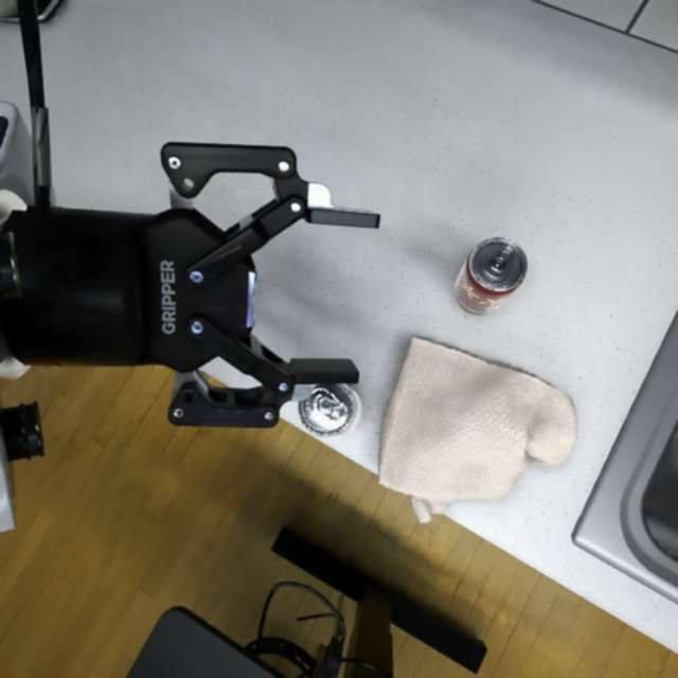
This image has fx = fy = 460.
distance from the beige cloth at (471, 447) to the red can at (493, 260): 18.5 centimeters.
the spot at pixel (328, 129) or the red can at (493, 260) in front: The red can at (493, 260).
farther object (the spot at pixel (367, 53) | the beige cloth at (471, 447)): The spot at pixel (367, 53).
